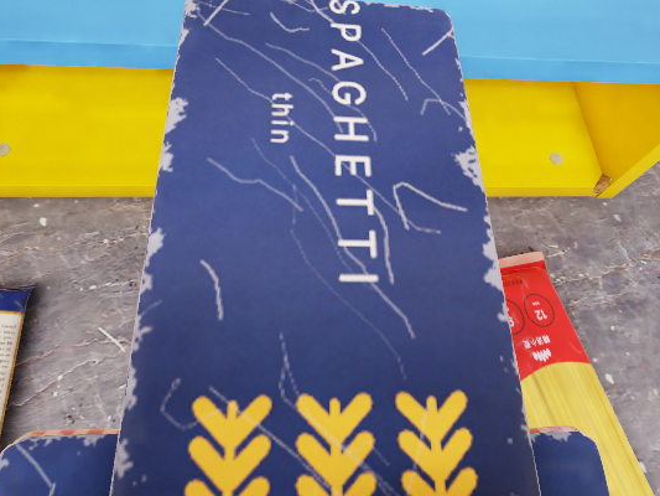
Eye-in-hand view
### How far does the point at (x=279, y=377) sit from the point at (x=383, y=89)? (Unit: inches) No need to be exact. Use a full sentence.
A string stretched from the point at (x=383, y=89) to the point at (x=279, y=377) would measure 3 inches.

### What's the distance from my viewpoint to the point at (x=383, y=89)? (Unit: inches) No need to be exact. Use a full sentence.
The depth of the point at (x=383, y=89) is 4 inches.

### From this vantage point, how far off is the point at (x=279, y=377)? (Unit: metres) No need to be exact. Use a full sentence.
The distance from the camera to the point at (x=279, y=377) is 0.08 metres.

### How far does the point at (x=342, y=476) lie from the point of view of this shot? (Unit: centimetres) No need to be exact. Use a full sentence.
The point at (x=342, y=476) sits 7 centimetres from the camera.

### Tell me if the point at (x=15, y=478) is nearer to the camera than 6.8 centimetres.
No.

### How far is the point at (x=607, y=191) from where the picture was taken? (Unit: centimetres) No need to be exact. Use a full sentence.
The camera is separated from the point at (x=607, y=191) by 37 centimetres.

